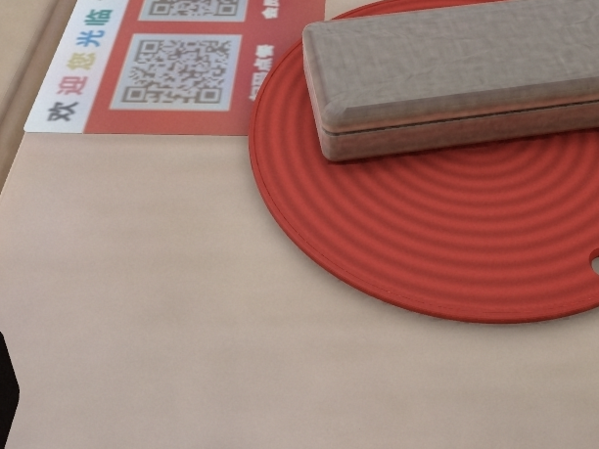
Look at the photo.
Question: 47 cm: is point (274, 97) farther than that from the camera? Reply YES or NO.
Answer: NO

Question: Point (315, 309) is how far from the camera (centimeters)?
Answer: 24.1 cm

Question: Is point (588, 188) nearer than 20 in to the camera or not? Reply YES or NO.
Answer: YES

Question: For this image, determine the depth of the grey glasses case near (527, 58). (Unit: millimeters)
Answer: 269 mm

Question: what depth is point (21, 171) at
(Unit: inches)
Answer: 11.2 in

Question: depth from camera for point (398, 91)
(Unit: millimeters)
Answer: 260 mm

